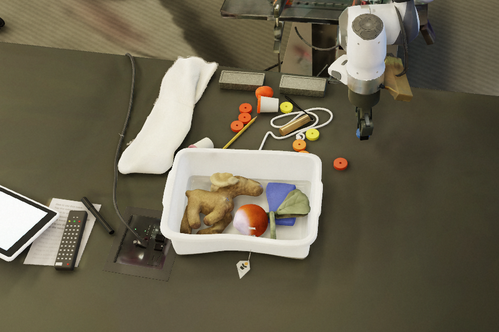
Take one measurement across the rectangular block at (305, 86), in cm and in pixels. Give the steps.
Physical span ≈ 12.9 cm
Edges: (279, 84), (326, 88)
Span in the image = √((326 - 279)² + (88 - 84)²) = 47 px
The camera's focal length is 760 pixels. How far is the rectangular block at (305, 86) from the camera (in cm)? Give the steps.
Depth = focal length · physical span / span in the image = 760 · 12.9 / 47 = 208.6 cm
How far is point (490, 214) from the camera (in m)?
1.808
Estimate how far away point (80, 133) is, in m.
2.118
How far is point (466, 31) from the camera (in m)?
3.274
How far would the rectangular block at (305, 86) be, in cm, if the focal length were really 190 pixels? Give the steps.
Depth = focal length · physical span / span in the image = 190 · 12.9 / 47 = 52.1 cm
